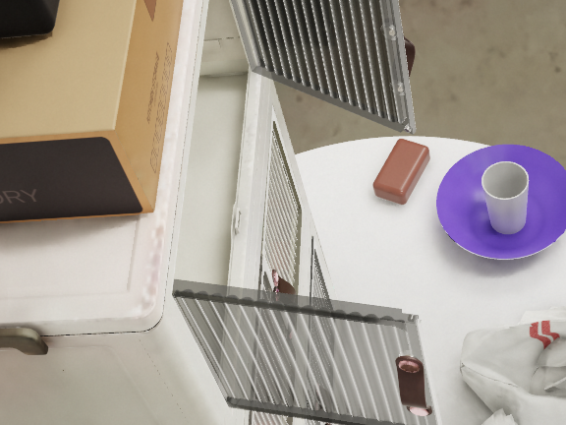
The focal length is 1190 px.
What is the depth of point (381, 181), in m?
1.803
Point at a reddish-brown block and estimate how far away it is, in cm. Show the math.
Pixel: (394, 182)
Opposite edges: (386, 199), (417, 142)
Size in the image = √((417 - 386)² + (199 - 142)²) = 65 px
Actual size ≈ 10.2 cm
Distance = focal length · actual size / size in the image = 1190 · 10.2 / 65 = 186.7 cm
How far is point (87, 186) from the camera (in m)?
0.830
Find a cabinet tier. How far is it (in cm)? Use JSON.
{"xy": [284, 232], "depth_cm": 136.0}
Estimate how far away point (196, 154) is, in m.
1.240
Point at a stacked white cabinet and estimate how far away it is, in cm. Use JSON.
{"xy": [314, 285], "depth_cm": 152.6}
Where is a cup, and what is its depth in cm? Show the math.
Pixel: (506, 203)
Opposite edges: (485, 197), (527, 197)
Size in the image = 527 - 485 = 42 px
Actual size ≈ 6.0 cm
Distance = focal length · actual size / size in the image = 1190 · 6.0 / 42 = 170.0 cm
